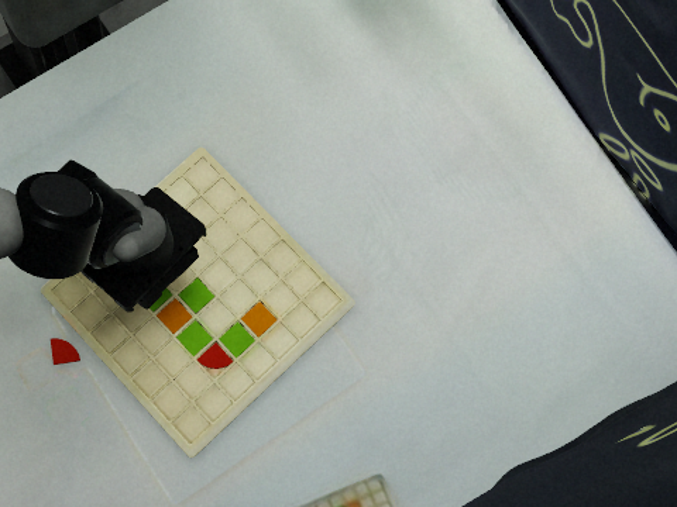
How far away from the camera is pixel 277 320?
1140 mm

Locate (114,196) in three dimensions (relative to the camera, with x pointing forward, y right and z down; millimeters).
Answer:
(909, -175, -45)

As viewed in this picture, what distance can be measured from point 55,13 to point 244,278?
321 mm

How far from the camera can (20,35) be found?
1165 millimetres

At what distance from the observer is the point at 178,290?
1.137 meters

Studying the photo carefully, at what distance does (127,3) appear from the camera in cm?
180.1

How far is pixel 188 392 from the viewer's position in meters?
1.117

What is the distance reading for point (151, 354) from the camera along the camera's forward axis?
1.122m

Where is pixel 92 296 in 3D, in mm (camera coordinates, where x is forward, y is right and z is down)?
(1129, -240, 42)

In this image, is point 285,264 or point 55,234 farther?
point 285,264

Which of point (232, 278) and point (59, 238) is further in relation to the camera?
point (232, 278)

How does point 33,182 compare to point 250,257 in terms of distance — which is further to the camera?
point 250,257

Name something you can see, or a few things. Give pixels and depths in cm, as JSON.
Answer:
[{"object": "wooden grid board", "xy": [255, 249], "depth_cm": 115.5}]

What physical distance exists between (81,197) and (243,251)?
1.060 feet

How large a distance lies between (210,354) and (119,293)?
0.153 m

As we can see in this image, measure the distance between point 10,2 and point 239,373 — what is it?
0.415m

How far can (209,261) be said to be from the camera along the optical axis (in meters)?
1.150

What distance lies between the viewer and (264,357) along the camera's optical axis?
1.133 metres
